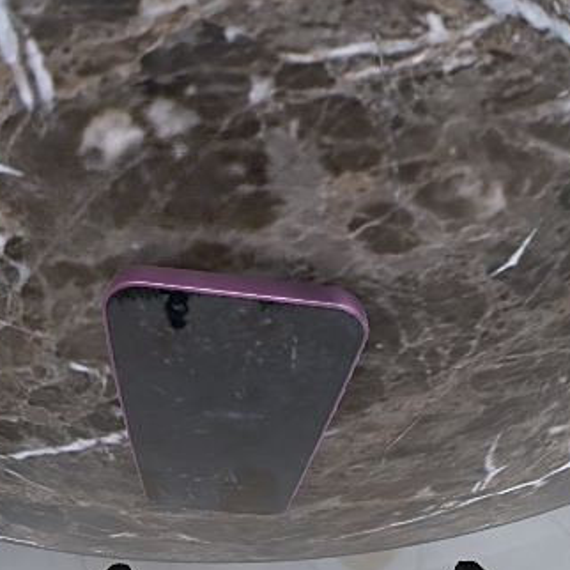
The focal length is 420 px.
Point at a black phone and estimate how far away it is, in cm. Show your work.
Position in the image: (248, 397)
Edge pixels: (115, 381), (336, 405)
Size in pixels = √((336 − 115)² + (405 − 381)²) = 222 px
True size ≈ 7.0 cm
Depth = focal length × true size / size in pixels = 420 × 7.0 / 222 = 13.2 cm
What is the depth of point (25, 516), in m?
0.240
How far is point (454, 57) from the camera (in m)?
0.075
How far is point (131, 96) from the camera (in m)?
0.079
